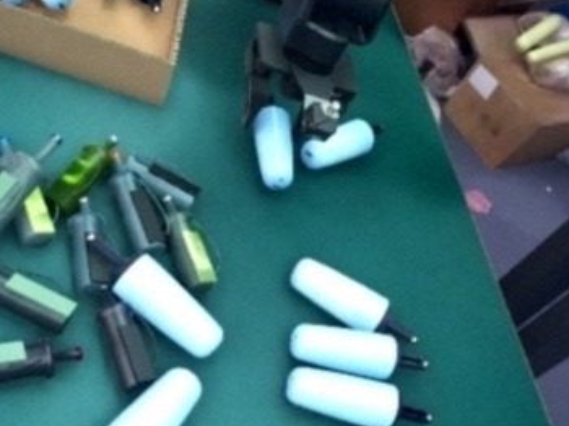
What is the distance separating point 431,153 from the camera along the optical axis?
0.874 meters

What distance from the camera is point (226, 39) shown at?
0.846m

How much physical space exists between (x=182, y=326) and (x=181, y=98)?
31.2 cm

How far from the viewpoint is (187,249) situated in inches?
22.57

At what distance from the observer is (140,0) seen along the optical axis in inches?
31.74

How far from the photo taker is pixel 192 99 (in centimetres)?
74.6

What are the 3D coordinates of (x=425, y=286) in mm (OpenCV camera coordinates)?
(152, 81, 704)

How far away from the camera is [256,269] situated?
2.048 feet

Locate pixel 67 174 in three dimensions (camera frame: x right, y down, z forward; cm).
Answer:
(-18.3, -3.0, 57.0)

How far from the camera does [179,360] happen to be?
0.528m

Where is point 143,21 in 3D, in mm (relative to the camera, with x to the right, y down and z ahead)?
(-160, -214, 794)

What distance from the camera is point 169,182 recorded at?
0.615m

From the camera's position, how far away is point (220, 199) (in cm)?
66.5
